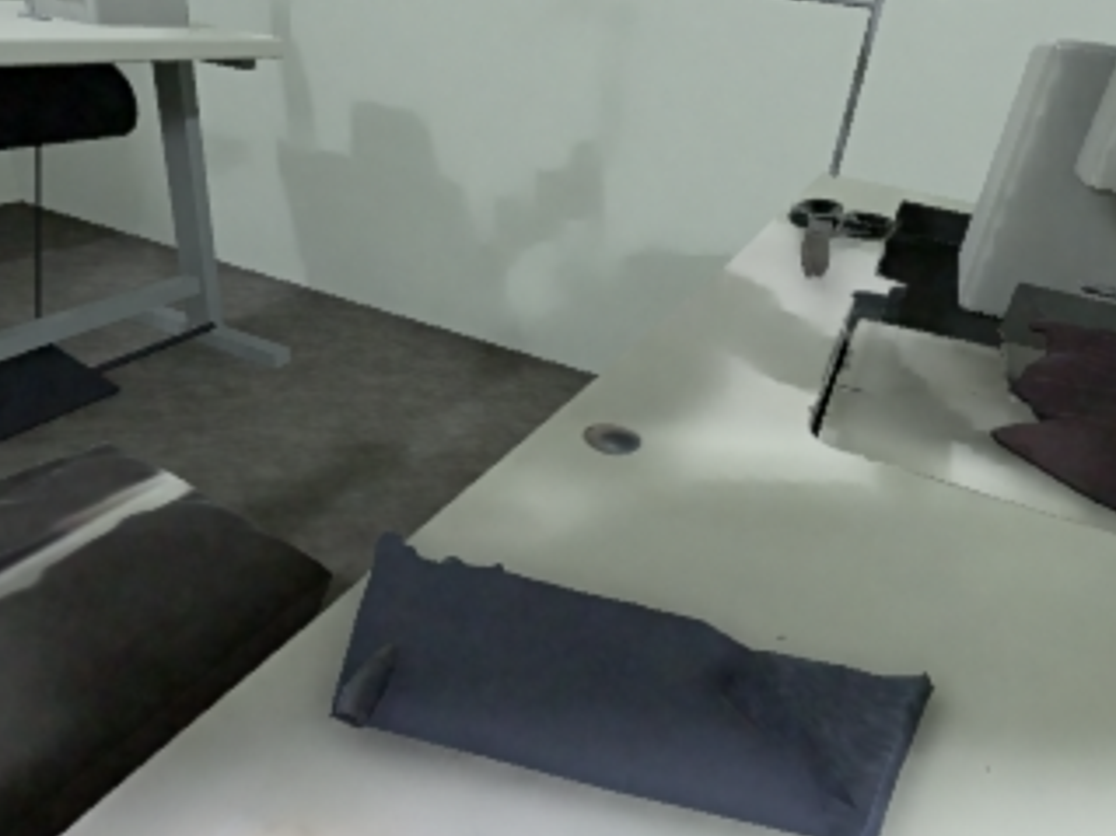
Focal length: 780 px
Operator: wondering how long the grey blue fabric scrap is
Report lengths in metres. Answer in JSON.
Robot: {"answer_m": 0.154}
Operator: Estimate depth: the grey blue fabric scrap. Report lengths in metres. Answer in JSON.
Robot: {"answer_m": 0.203}
